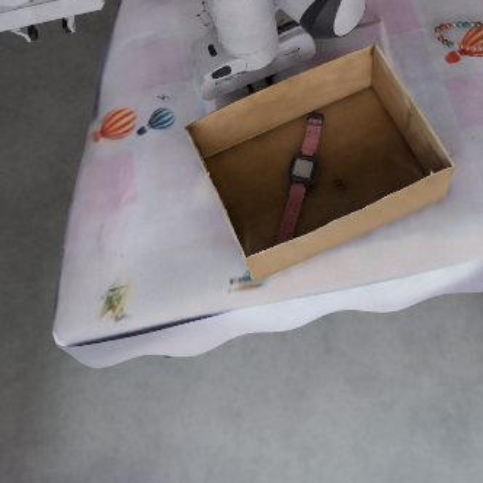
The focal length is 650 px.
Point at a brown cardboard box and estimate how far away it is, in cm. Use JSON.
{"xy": [397, 166], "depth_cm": 102.1}
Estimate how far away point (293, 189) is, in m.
1.024
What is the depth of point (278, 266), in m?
0.962
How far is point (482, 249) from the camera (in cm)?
94.8
